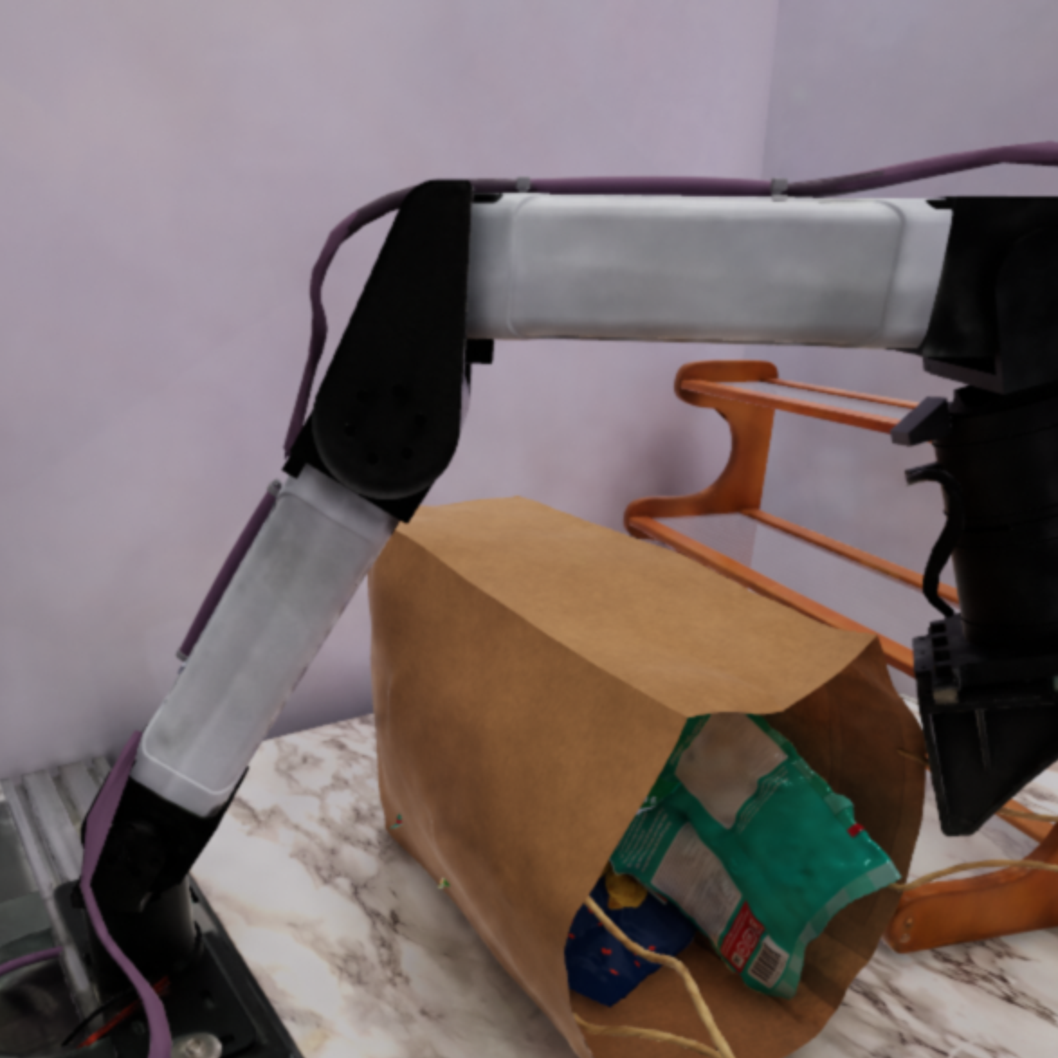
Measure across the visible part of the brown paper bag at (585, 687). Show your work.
True span ≈ 36.4 cm
Opposite edges: (426, 504), (846, 987)
Span in the image = √((846 − 426)² + (987 − 504)²) = 640 px
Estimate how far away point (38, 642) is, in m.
0.772
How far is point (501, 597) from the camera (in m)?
0.495
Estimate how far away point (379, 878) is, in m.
0.654
